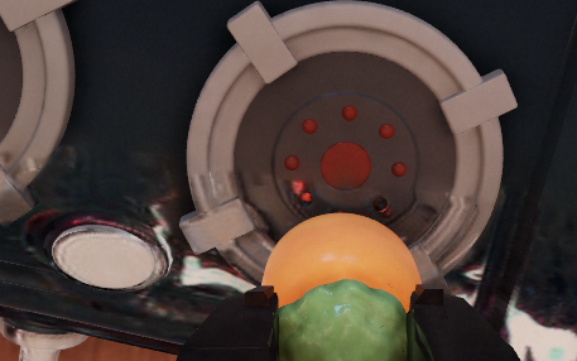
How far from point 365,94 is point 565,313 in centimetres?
8.1

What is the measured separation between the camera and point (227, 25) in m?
0.217

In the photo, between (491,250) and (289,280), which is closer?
(289,280)

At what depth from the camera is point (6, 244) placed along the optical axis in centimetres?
24.1

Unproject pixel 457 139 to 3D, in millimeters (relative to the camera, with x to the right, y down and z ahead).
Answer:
(43, -10, 226)

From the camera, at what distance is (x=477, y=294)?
9.53 inches

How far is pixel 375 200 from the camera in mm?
229

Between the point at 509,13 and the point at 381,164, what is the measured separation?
49 mm

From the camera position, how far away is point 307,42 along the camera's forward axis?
0.721 ft

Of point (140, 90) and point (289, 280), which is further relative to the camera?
point (140, 90)

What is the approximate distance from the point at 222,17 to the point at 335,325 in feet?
0.297

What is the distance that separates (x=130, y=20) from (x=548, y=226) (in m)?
0.118

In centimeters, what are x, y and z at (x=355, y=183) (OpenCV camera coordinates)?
(1.7, 0.1, 22.7)

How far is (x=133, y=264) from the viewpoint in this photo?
0.234 metres

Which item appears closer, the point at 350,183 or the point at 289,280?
the point at 289,280

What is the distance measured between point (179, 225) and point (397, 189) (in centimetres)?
5.6

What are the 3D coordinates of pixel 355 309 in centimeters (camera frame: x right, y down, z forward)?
(1.3, 2.5, 17.0)

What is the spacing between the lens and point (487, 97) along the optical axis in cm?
22.0

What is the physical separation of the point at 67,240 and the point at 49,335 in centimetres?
3.8

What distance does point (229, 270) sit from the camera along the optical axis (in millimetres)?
242

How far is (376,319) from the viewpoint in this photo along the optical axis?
17.1 centimetres
